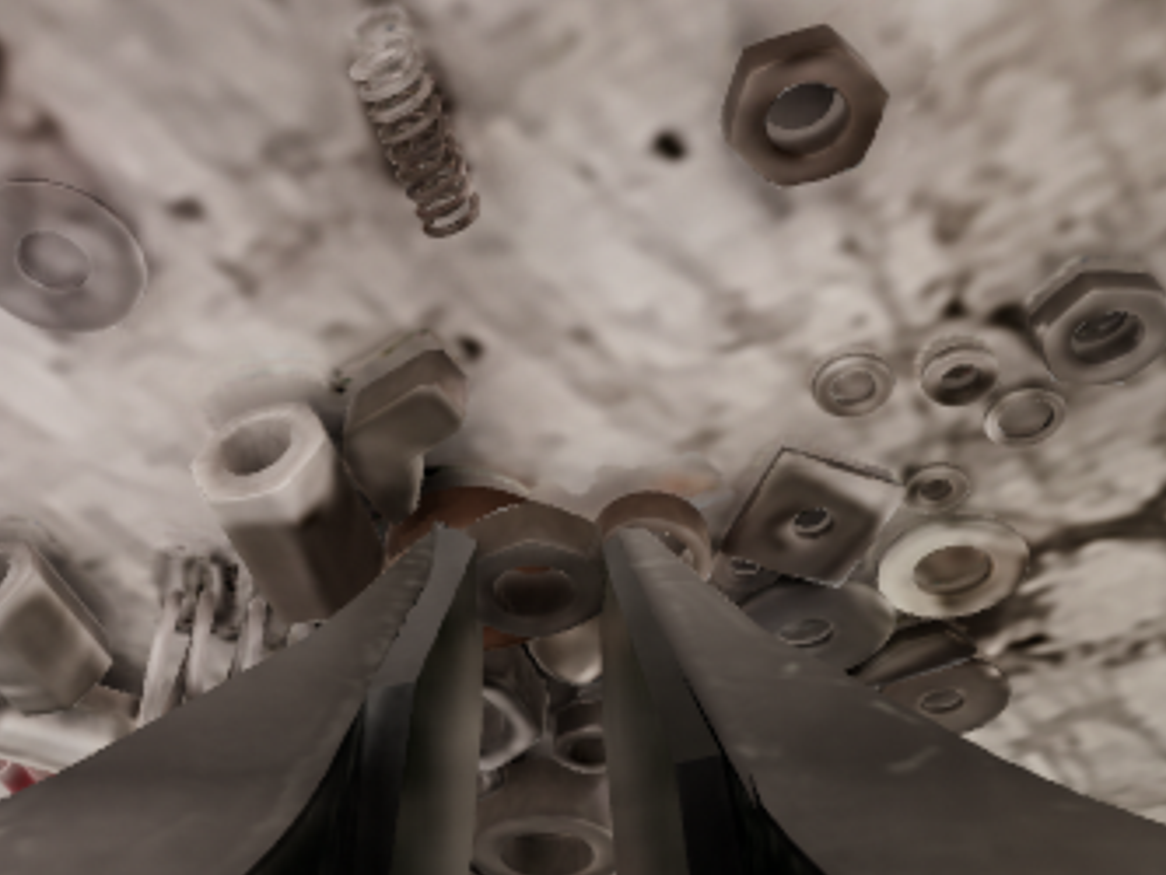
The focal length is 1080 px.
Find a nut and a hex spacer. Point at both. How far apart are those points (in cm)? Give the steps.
Nut: at (495, 533), depth: about 10.2 cm
Hex spacer: at (316, 551), depth: about 12.7 cm
Gap in the image plane: about 2.3 cm
Depth gap = 12.7 - 10.2 = 2.5 cm
Straight-line distance = sqrt(gap in the image plane^2 + depth gap^2) = sqrt(2.3^2 + 2.5^2) = 3.4 cm
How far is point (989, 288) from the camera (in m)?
0.12
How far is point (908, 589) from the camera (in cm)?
15.0
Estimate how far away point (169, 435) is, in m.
0.14
